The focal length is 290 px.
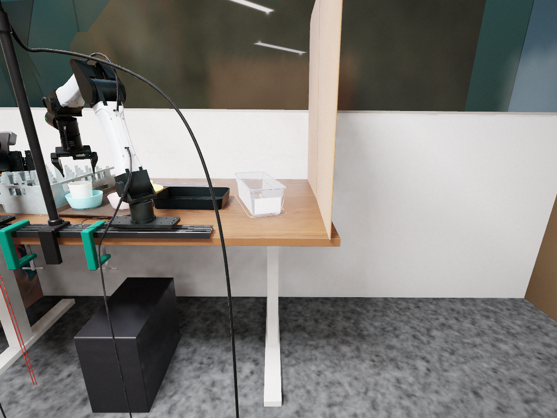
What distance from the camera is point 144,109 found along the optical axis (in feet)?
4.928

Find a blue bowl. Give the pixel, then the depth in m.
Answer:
[82, 204], 1.059 m

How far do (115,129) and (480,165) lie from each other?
1731 millimetres

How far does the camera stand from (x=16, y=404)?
1.163 metres

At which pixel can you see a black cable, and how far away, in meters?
[201, 158], 0.732 meters

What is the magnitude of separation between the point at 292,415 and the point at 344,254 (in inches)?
34.91

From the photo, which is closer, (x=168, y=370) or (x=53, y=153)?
(x=53, y=153)

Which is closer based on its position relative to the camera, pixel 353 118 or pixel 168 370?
pixel 168 370

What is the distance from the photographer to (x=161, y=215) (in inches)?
40.72

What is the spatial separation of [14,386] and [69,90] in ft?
4.132

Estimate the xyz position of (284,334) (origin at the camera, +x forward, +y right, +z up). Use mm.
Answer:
(1543, 30, -656)

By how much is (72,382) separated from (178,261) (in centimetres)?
72.3

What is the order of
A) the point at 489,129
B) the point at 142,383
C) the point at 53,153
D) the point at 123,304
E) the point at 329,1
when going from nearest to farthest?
the point at 329,1
the point at 53,153
the point at 142,383
the point at 123,304
the point at 489,129

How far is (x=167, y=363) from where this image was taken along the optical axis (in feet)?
4.351

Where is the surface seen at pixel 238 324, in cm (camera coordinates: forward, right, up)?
(161.0, -21.8, -63.2)

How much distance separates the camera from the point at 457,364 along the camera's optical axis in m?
1.369

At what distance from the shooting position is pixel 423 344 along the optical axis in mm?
1483

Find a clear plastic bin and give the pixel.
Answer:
[257, 194]

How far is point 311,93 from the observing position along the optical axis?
1358 mm

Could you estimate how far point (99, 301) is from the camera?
1.791 metres
